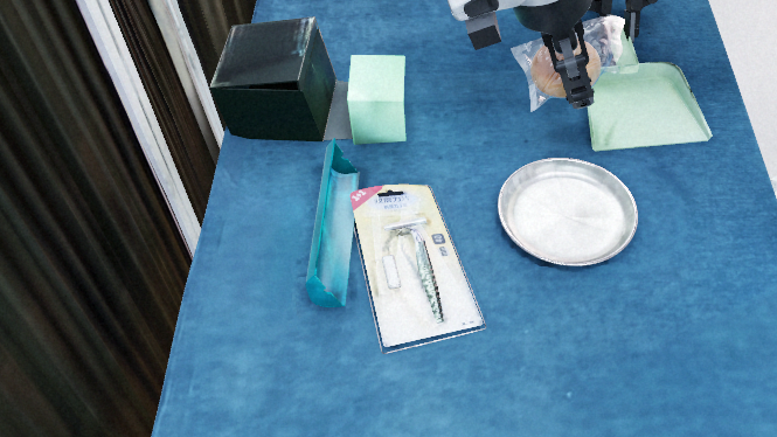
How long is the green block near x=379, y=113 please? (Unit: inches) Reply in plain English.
Maybe 3.9 in.
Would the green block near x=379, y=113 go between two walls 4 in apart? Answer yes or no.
yes
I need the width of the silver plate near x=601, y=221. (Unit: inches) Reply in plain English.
roughly 5.5 in
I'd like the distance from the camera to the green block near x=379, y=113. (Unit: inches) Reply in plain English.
Around 32.7 in.
